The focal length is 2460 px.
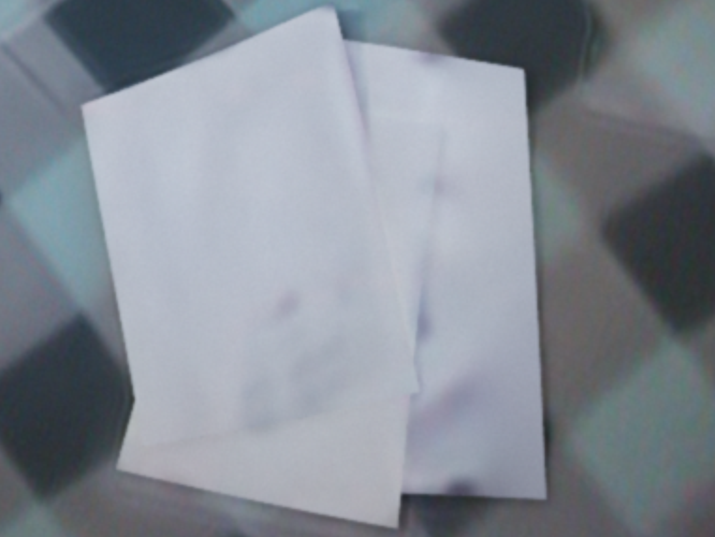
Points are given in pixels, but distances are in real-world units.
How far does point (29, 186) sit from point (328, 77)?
0.241 meters

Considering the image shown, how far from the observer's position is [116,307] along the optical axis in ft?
6.041

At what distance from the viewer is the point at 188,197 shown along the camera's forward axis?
1.845 metres

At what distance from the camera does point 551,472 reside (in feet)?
5.835

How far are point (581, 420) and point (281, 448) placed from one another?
0.221 m

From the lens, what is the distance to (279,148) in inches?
72.31

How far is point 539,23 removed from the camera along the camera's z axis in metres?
1.847

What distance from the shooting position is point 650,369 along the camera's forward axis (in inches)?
70.20

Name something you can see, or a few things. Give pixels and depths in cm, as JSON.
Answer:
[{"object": "white paper", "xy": [470, 328], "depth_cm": 179.6}, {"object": "paper sheet", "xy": [321, 466], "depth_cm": 180.2}]

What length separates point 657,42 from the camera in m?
1.841

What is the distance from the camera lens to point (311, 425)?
1.809m

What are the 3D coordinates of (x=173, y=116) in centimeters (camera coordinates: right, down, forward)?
(-13.9, -11.4, 185.4)

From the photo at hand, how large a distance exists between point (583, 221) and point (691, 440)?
0.179 m

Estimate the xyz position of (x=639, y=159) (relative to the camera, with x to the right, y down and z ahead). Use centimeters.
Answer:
(20.8, -8.0, 181.8)

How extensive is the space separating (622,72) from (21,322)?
19.15 inches
